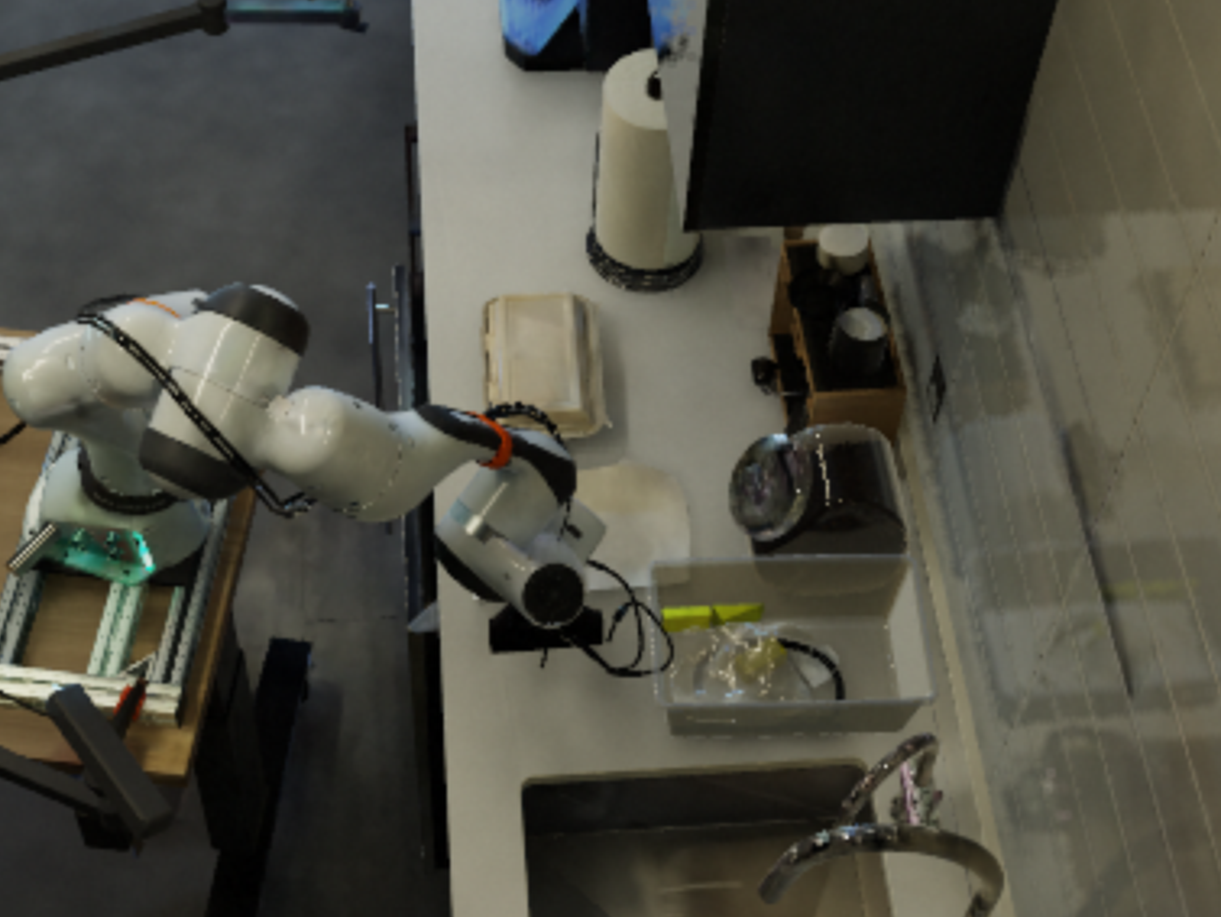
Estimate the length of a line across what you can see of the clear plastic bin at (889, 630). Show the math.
Actual size ≈ 32.7 cm
Edge pixels: (651, 649), (929, 641)
Apparent size = √((929 − 651)² + (649 − 641)²) = 278 px
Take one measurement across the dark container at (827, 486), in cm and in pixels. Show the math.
Actual size ≈ 15.5 cm
Edge pixels: (827, 425), (827, 554)
Apparent size = 554 − 425 = 129 px
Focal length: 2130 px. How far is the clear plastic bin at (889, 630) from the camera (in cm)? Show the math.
Distance = focal length × actual size ÷ apparent size = 2130 × 32.7 ÷ 278 = 250.5 cm
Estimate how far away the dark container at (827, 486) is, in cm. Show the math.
Distance = focal length × actual size ÷ apparent size = 2130 × 15.5 ÷ 129 = 255.9 cm
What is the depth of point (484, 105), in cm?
318.3
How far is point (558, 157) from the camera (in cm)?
312.2
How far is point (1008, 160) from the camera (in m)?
2.196
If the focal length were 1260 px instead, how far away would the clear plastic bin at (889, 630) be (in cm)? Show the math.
Distance = focal length × actual size ÷ apparent size = 1260 × 32.7 ÷ 278 = 148.2 cm
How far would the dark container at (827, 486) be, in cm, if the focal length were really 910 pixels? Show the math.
Distance = focal length × actual size ÷ apparent size = 910 × 15.5 ÷ 129 = 109.3 cm
